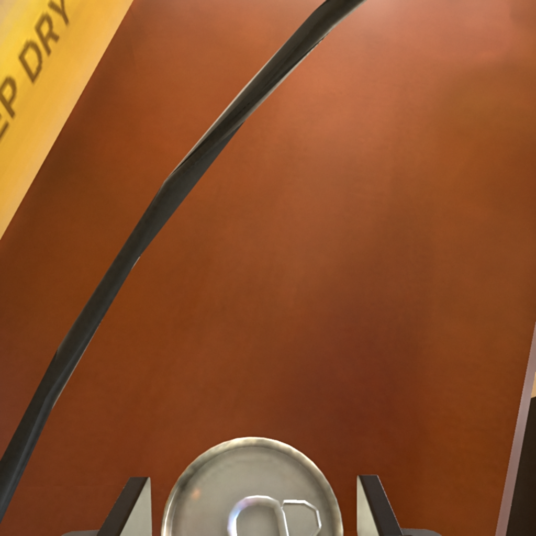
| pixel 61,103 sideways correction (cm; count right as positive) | -11.1 |
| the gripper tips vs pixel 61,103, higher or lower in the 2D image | lower |
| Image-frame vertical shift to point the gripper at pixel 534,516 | down |
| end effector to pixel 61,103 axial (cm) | 12.3 |
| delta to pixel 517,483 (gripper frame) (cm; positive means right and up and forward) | (+22.0, -12.3, +26.8) |
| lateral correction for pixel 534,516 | right |
